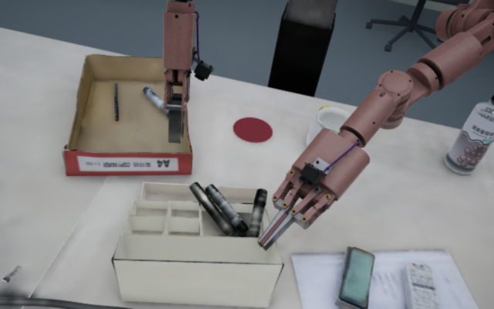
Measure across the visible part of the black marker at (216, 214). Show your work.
Real size ≈ 10.2 cm
Endpoints: (192, 183), (230, 233)
Size in pixels = sqrt((230 - 192)^2 + (233 - 183)^2) = 63 px
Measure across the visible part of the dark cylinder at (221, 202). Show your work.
Real size ≈ 9.6 cm
Endpoints: (208, 186), (245, 232)
Size in pixels = sqrt((245 - 208)^2 + (232 - 186)^2) = 59 px
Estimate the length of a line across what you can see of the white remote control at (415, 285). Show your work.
Real size ≈ 4.9 cm
Endpoints: (405, 287), (435, 283)
Size in pixels = sqrt((435 - 405)^2 + (287 - 283)^2) = 30 px
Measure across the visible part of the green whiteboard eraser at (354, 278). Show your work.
Real size ≈ 4.8 cm
Endpoints: (340, 276), (371, 281)
Size in pixels = sqrt((371 - 340)^2 + (281 - 276)^2) = 31 px
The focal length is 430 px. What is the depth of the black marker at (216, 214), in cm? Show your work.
Depth = focal length * real size / size in pixels = 430 * 10.2 / 63 = 69.6 cm
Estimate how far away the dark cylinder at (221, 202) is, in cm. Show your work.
Depth = focal length * real size / size in pixels = 430 * 9.6 / 59 = 70.0 cm
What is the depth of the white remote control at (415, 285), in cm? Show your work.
Depth = focal length * real size / size in pixels = 430 * 4.9 / 30 = 70.2 cm
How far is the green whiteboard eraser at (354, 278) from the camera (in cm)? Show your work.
Depth = focal length * real size / size in pixels = 430 * 4.8 / 31 = 66.6 cm
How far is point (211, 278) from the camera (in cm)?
58.6
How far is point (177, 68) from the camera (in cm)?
63.4
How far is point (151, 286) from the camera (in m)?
0.60
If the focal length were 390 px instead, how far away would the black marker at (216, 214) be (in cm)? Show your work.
Depth = focal length * real size / size in pixels = 390 * 10.2 / 63 = 63.1 cm
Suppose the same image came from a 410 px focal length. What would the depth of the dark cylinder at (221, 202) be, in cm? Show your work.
Depth = focal length * real size / size in pixels = 410 * 9.6 / 59 = 66.7 cm
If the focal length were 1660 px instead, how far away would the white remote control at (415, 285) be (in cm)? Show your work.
Depth = focal length * real size / size in pixels = 1660 * 4.9 / 30 = 271.1 cm
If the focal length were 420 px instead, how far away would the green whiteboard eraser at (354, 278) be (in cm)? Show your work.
Depth = focal length * real size / size in pixels = 420 * 4.8 / 31 = 65.0 cm
